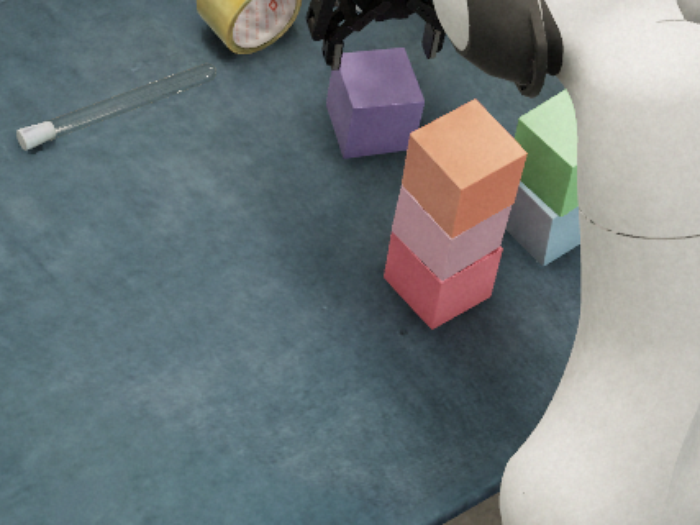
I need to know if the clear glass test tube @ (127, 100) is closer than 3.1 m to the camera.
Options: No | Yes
Yes

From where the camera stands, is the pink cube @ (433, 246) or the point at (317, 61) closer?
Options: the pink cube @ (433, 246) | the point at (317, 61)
the pink cube @ (433, 246)

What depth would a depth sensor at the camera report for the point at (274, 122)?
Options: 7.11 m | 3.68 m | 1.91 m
1.91 m

